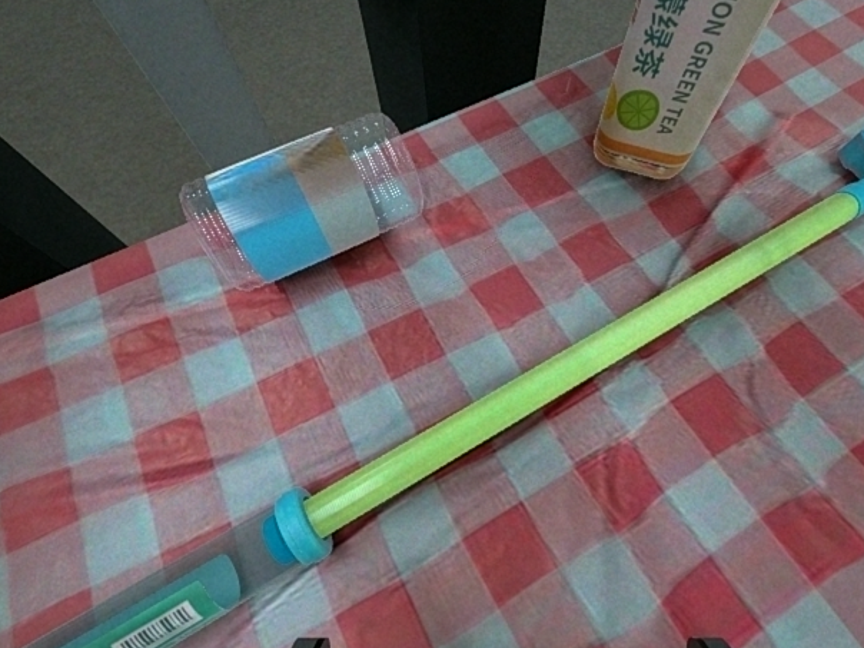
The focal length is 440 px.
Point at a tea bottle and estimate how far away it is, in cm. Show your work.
Position in the image: (691, 62)
Edges: (633, 10), (739, 70)
Span in pixels = √((739 − 633)² + (70 − 10)²) = 122 px
Physical span ≈ 5.9 cm
Depth = focal length × physical span / span in pixels = 440 × 5.9 / 122 = 21.3 cm
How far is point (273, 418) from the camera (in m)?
0.224
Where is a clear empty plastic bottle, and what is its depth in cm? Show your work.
Position in the image: (268, 238)
Edges: (200, 243), (411, 159)
Span in pixels = √((411 − 200)² + (243 − 159)²) = 227 px
Physical span ≈ 10.8 cm
Depth = focal length × physical span / span in pixels = 440 × 10.8 / 227 = 20.9 cm
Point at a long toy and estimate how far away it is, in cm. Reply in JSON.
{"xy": [129, 644], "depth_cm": 16.2}
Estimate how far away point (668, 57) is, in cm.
21.5
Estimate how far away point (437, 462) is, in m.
0.195
